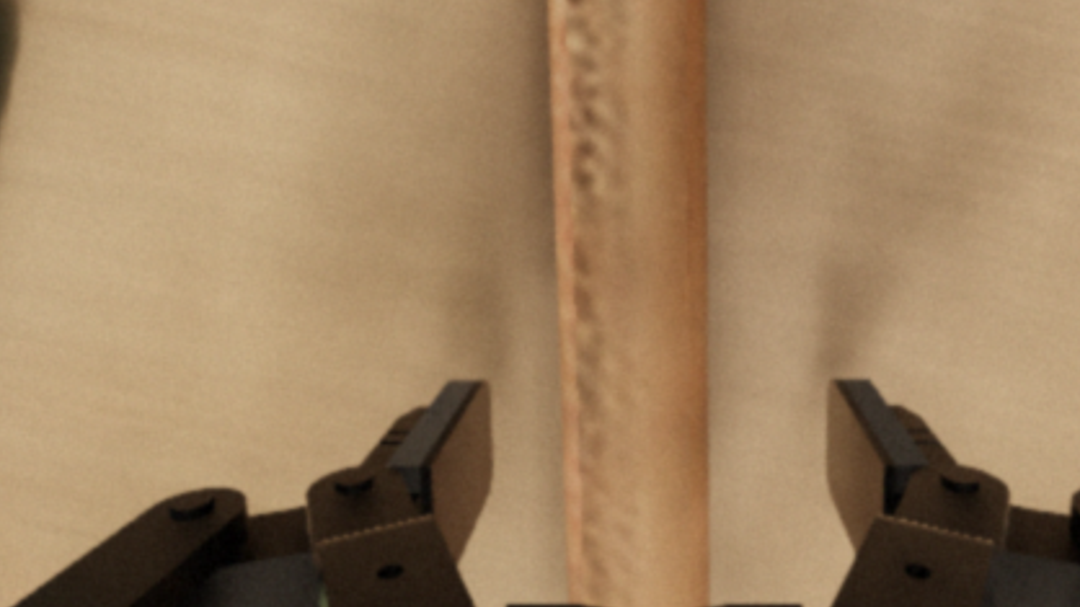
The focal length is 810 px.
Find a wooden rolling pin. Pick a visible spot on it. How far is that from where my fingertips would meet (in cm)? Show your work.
Where the fingertips would meet: pixel (658, 432), depth ≈ 15.1 cm
Wooden rolling pin: pixel (647, 125), depth ≈ 13.5 cm
Ahead = object depth - fingertip depth = 13.5 - 15.1 = -1.6 cm
Right of the fingertips ≈ -0.2 cm
Down from the fingertips ≈ -5.5 cm
Straight-line distance = √(ahead² + right² + down²) = √((-1.6)² + (-0.2)² + (-5.5)²) = 5.7 cm
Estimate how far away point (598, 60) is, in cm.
13.3
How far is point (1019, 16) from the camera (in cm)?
15.9
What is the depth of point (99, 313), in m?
0.17
